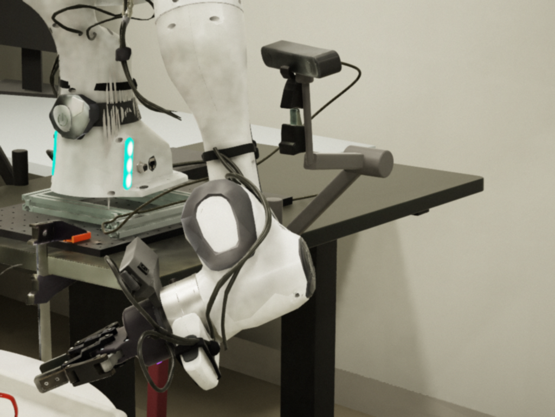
**Please report the distance between the lens and the spot at [86, 34].**
230 centimeters

**Quick one: depth of the spot at [75, 313]?**
253 centimeters

**In terms of depth, which comes first from the camera: the spot at [124, 244] or the spot at [191, 277]?**
the spot at [191, 277]

**What's the camera depth reading for the spot at [246, 260]?**
187 centimeters

